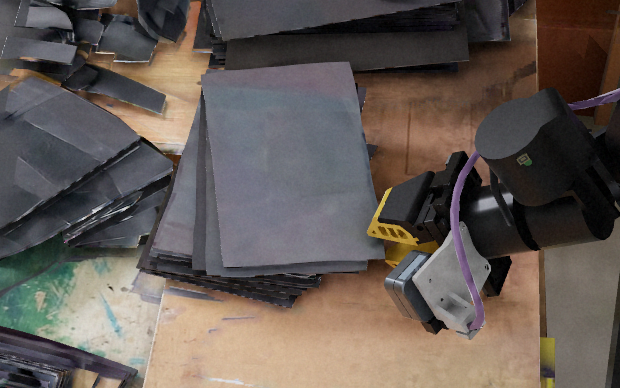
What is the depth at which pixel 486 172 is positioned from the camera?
5.581 ft

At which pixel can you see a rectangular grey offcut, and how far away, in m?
(46, 49), 1.759 m

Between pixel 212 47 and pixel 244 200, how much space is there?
0.26m

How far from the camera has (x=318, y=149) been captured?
5.362 ft

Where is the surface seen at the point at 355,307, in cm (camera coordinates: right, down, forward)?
(3.7, 9.2, 156.3)

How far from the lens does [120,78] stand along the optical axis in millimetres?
1776

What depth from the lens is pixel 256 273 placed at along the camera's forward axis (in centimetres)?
153.5

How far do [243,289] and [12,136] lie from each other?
0.26 meters

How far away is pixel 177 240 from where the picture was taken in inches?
61.78

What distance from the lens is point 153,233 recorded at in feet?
5.29

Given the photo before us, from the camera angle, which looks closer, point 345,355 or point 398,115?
point 345,355

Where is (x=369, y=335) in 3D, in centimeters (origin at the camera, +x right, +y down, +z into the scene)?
(4.7, 11.3, 153.7)

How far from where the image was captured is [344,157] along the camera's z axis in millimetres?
1627

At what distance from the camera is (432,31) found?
1792 mm

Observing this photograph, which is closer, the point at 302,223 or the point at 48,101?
the point at 302,223

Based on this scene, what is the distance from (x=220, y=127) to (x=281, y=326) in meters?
0.20

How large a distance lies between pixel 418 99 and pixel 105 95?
28.8 centimetres

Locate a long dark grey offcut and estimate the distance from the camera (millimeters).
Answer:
[126, 87], 1766 millimeters

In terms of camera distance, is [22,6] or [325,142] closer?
[325,142]
